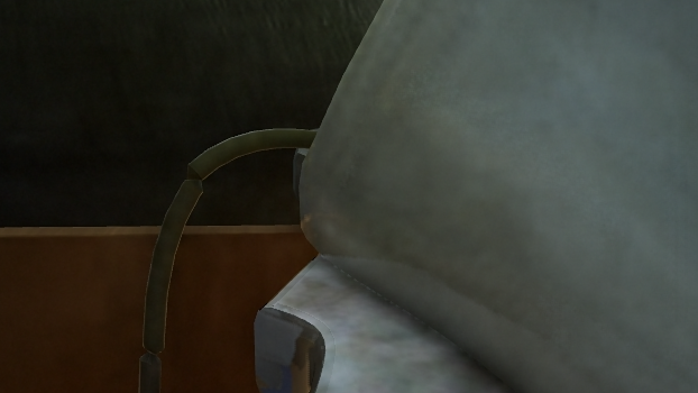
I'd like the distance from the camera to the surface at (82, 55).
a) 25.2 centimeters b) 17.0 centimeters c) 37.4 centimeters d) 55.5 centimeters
a
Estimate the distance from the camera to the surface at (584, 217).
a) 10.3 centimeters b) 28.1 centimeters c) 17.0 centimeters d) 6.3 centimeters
d
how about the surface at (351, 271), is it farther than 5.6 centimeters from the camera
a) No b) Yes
b
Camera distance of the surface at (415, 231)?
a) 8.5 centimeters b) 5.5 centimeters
a
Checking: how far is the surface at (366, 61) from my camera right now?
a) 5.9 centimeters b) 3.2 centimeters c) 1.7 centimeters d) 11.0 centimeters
d
